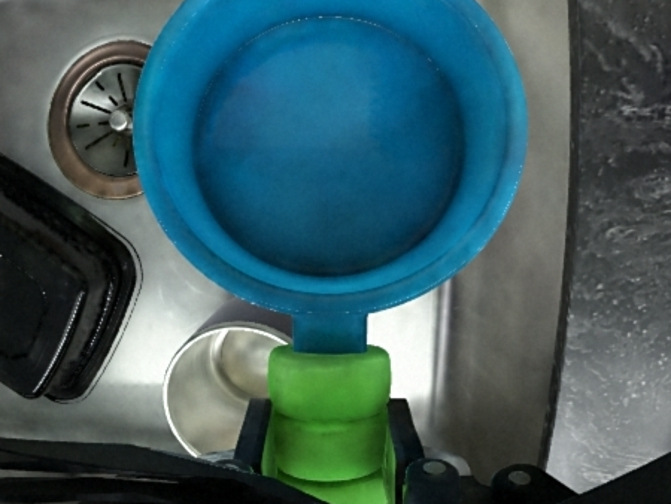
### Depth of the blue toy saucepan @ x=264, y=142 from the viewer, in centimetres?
Approximately 19.0 centimetres.

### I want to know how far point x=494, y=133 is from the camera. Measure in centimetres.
The depth is 16.3 centimetres.

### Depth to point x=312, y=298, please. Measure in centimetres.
Looks like 15.1 centimetres.

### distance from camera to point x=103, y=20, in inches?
About 13.6 inches from the camera.

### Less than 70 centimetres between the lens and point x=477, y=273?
Yes

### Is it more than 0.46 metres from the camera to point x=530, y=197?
No

